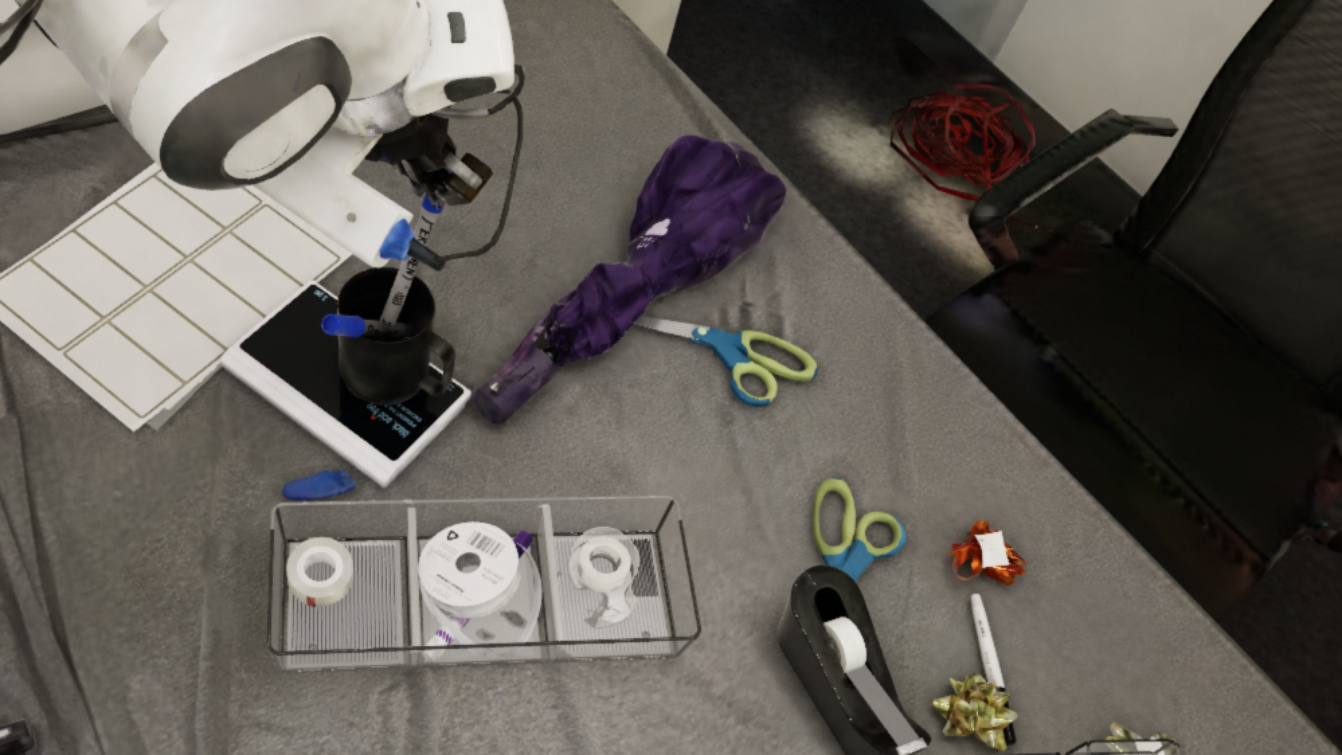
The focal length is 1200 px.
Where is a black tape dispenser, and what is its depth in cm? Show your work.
Pixel: (860, 716)
Endpoints: (804, 688), (882, 651)
Apparent size = √((882 − 804)² + (688 − 651)²) = 86 px
Actual size ≈ 7.1 cm
Distance from the camera = focal length × actual size ÷ apparent size = 1200 × 7.1 ÷ 86 = 99.1 cm
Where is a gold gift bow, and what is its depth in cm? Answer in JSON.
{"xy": [986, 711], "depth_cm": 97.0}
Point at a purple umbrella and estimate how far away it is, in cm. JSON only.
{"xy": [677, 227], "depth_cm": 117.0}
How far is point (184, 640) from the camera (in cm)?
94.5
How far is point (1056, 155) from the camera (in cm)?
156.0
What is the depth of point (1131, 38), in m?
2.205
